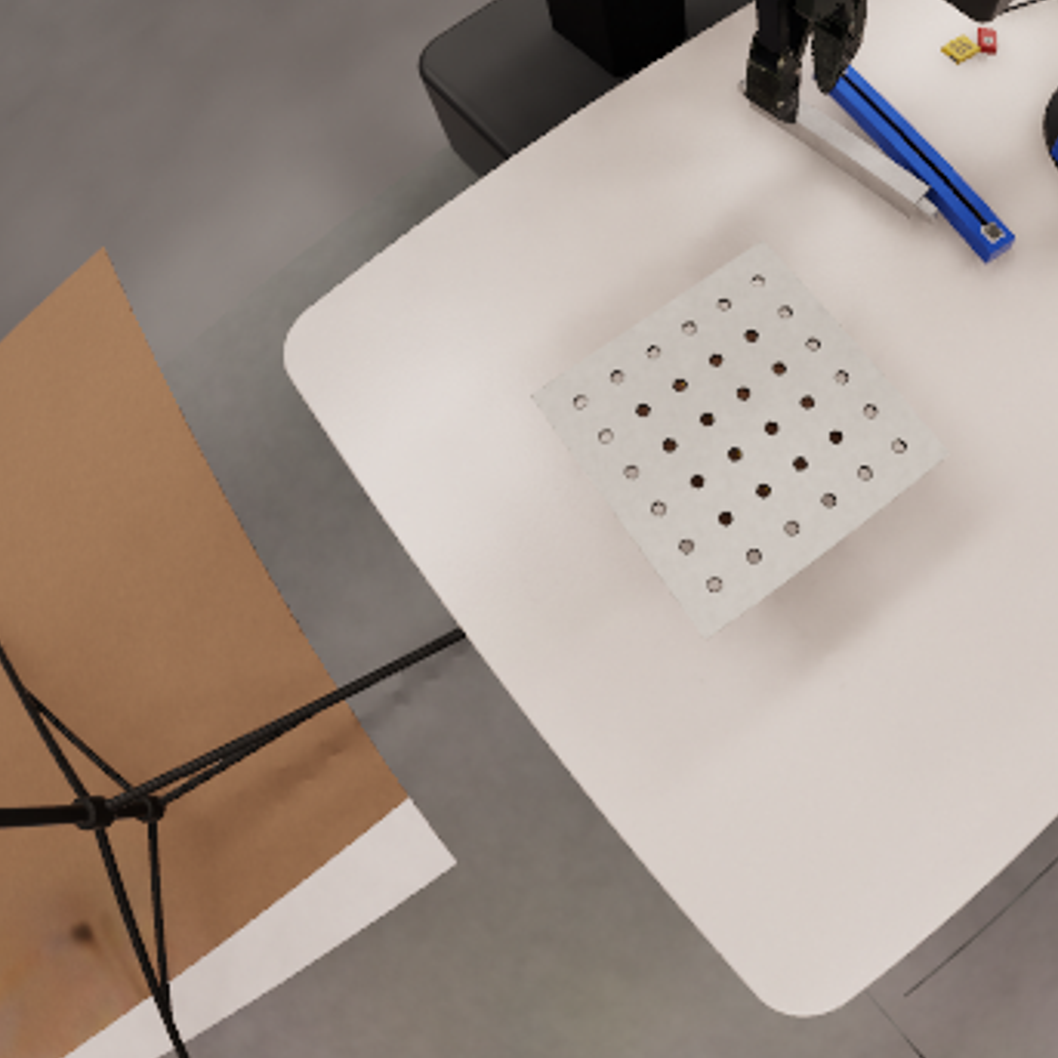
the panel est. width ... 16.5 cm
